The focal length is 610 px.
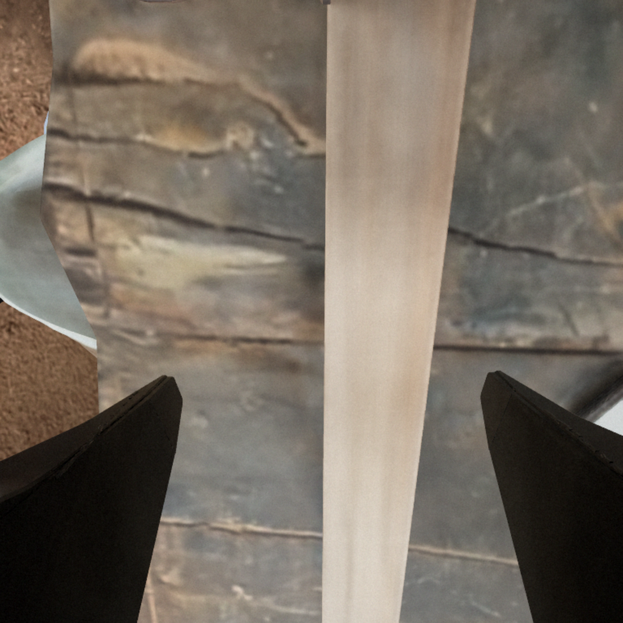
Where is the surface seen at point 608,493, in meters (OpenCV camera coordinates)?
(0.042, 0.026, 0.087)

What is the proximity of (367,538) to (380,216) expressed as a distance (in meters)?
0.11

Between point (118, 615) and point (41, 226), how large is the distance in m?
0.33

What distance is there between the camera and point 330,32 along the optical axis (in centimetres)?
12.0

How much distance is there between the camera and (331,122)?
5.11 inches

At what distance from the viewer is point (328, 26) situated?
12.0 centimetres

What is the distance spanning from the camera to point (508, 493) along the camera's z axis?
5.22 inches

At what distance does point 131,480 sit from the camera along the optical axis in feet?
0.40

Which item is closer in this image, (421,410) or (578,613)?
(578,613)

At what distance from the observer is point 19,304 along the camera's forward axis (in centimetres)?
34.7

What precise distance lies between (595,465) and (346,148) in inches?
3.12

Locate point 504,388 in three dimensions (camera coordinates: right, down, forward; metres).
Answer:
(0.041, 0.017, 0.132)

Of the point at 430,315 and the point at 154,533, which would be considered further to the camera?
the point at 430,315

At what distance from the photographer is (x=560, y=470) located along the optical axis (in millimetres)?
104

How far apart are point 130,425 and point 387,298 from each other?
6.8 cm

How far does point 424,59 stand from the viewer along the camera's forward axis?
0.12 metres

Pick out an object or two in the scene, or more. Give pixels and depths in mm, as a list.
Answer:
- long light brown wooden plank (372, 259): 147 mm

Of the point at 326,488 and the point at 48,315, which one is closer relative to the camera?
the point at 326,488
